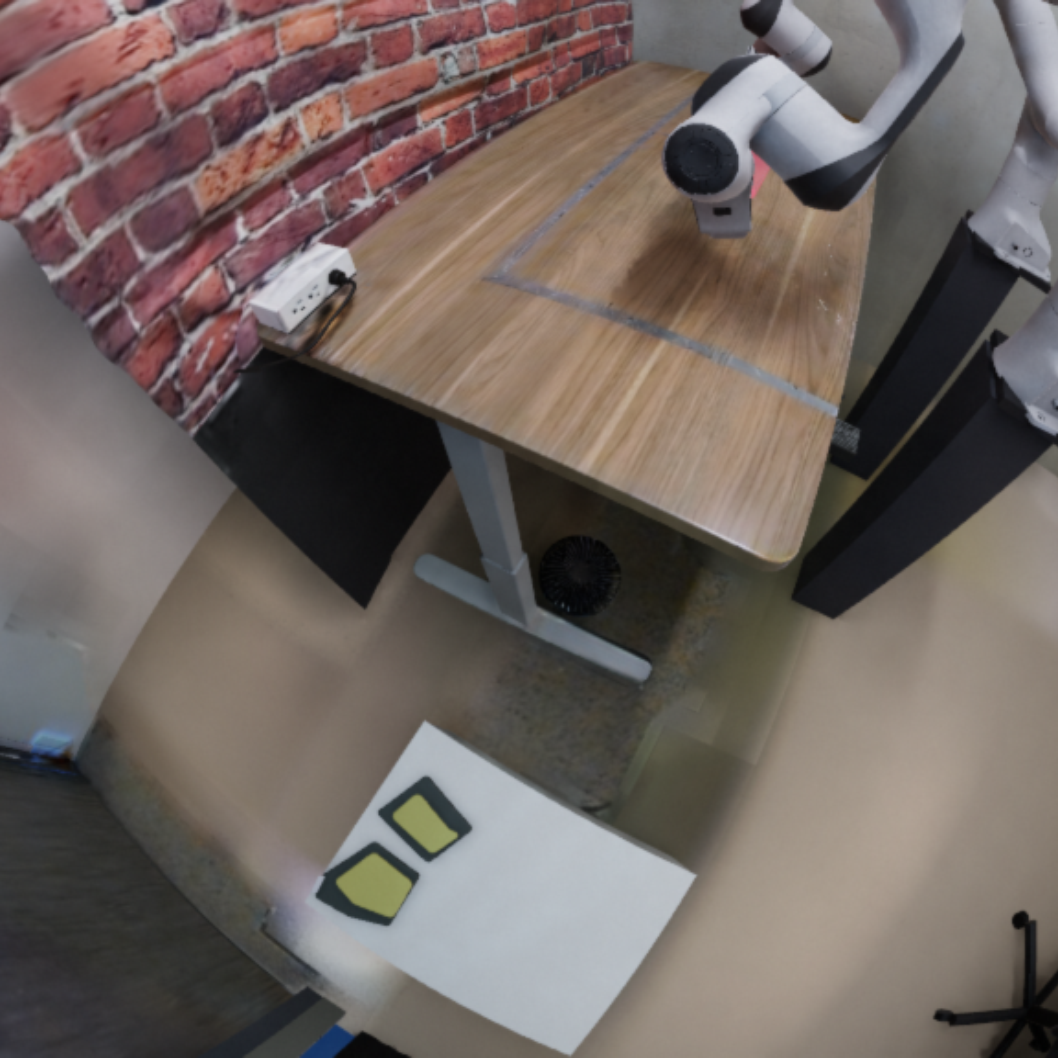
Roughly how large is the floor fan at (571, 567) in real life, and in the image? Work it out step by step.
Real size ≈ 20.5 cm
Edge pixels: (551, 547), (609, 606)
Apparent size = √((609 - 551)² + (606 - 547)²) = 83 px
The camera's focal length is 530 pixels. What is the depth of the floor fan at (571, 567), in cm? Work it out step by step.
Distance from the camera = focal length × real size / apparent size = 530 × 20.5 / 83 = 130.9 cm
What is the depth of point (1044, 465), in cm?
149.5
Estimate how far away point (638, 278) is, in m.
0.64
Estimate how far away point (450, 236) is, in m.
0.70
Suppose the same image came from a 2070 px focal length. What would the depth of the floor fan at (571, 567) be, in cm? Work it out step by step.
Distance from the camera = focal length × real size / apparent size = 2070 × 20.5 / 83 = 511.3 cm
